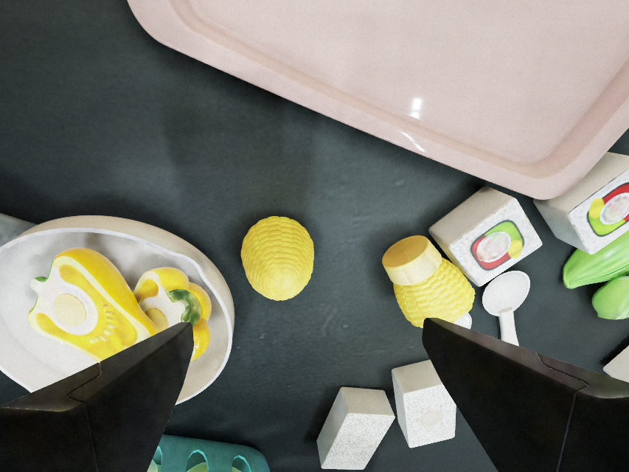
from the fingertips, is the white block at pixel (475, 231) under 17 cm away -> Yes
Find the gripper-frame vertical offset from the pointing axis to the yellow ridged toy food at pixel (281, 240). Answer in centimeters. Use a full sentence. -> In the gripper's own frame, the vertical correction needed to align with the yellow ridged toy food at pixel (281, 240) is 2.7 cm up.
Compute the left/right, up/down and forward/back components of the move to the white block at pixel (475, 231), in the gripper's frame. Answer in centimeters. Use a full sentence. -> In the gripper frame, the offset from the fingertips to the white block at pixel (475, 231) is 8.5 cm right, 3.0 cm up and 4.3 cm forward.
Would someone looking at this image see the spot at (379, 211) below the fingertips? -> No.
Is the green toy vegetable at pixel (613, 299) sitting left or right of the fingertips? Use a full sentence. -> To bring the tool in line with the green toy vegetable at pixel (613, 299), nudge it right.
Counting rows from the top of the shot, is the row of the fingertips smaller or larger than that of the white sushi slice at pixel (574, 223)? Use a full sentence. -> The row number is larger for the fingertips.
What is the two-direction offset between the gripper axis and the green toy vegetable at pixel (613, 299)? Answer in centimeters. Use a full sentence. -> The in-plane displacement from the gripper axis to the green toy vegetable at pixel (613, 299) amounts to 19.1 cm right and 1.7 cm down.
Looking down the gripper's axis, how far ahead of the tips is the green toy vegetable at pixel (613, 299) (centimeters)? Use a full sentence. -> In the gripper's forward direction, the gap from the tips to the green toy vegetable at pixel (613, 299) measures 6.7 cm.
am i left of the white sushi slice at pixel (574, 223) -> Yes
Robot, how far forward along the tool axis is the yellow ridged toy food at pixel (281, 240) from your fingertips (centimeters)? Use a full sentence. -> The approach depth from the fingertips to the yellow ridged toy food at pixel (281, 240) is about 3.5 cm.
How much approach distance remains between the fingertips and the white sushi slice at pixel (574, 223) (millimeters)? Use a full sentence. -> Counting only the direction the gripper points, the white sushi slice at pixel (574, 223) is ahead of the jaw tips by 46 mm.
